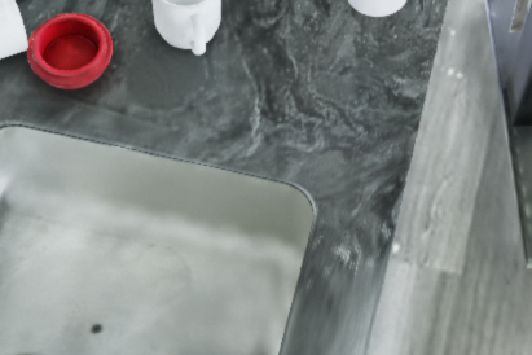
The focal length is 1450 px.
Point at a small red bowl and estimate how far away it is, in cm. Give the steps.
Pixel: (57, 60)
Endpoints: (27, 51), (112, 51)
Apparent span = 112 − 27 = 85 px
Real span ≈ 9.8 cm
Depth = focal length × real span ÷ apparent span = 1450 × 9.8 ÷ 85 = 167.2 cm
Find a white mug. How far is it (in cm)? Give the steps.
Pixel: (187, 25)
Endpoints: (153, 3), (221, 3)
Apparent span = 221 − 153 = 68 px
Real span ≈ 7.7 cm
Depth = focal length × real span ÷ apparent span = 1450 × 7.7 ÷ 68 = 164.2 cm
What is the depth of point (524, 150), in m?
2.48
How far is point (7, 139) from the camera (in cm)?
167.1
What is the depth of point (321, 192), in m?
1.58
